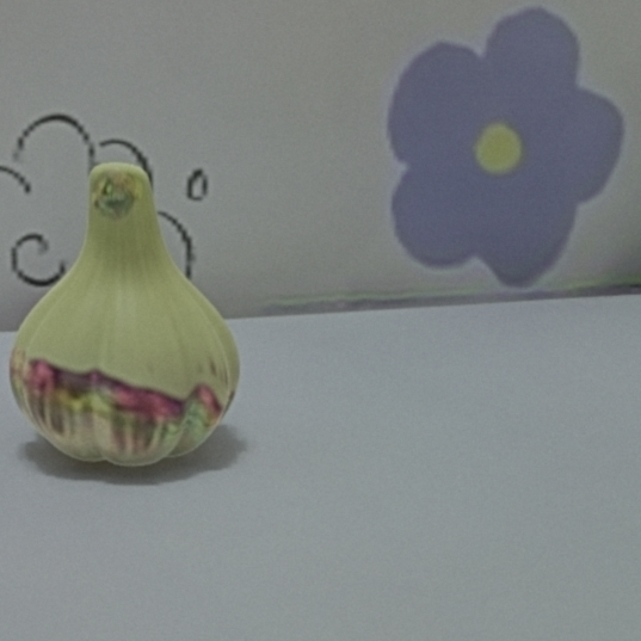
| the pale yellow garlic bulb at [142, 380] camera distance | 26.7 cm |
| the spot at [205, 320] camera distance | 28.5 cm |
| the spot at [170, 322] camera distance | 27.6 cm |
| the spot at [225, 396] camera distance | 28.5 cm |
| the spot at [119, 315] camera distance | 27.1 cm |
| the spot at [124, 258] camera distance | 27.8 cm |
